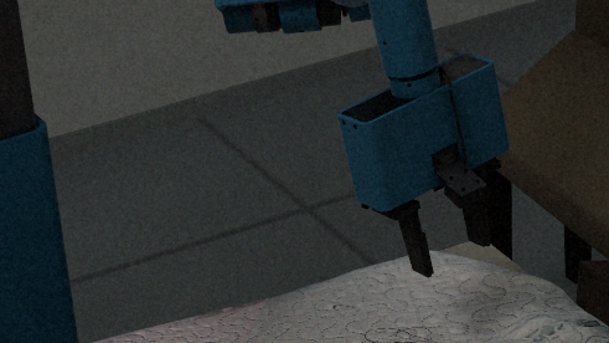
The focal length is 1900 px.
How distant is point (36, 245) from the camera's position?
2.049 m

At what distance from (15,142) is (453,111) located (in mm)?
569

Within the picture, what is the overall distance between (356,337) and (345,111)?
25.5cm

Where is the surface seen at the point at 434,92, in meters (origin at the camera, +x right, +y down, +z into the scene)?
(0.109, -0.066, 1.602)

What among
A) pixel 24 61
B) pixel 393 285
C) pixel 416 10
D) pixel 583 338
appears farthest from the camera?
pixel 24 61

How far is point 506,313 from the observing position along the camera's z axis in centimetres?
177.8

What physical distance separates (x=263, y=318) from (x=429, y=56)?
1.153ft

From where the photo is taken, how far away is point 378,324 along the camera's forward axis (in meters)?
1.776

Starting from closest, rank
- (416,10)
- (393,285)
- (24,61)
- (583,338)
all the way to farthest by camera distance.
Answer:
(416,10) → (583,338) → (393,285) → (24,61)

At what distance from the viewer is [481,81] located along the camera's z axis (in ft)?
5.336

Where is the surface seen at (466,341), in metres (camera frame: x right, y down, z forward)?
(0.149, 0.155, 1.745)

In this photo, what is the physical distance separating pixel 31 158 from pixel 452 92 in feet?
1.899

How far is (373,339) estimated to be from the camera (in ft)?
5.750

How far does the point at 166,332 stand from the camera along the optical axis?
179.0 centimetres

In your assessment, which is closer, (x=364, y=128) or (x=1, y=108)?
(x=364, y=128)

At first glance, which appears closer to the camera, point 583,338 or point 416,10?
point 416,10

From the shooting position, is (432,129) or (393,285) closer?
(432,129)

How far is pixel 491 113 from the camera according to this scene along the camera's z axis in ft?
5.385

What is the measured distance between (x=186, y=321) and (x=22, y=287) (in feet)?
1.039

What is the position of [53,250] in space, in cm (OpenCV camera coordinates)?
(-27.3, 8.6, 206.3)

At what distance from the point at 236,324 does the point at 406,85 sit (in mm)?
334

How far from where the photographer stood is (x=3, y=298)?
2.053 meters

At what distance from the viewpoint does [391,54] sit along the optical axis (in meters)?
1.585
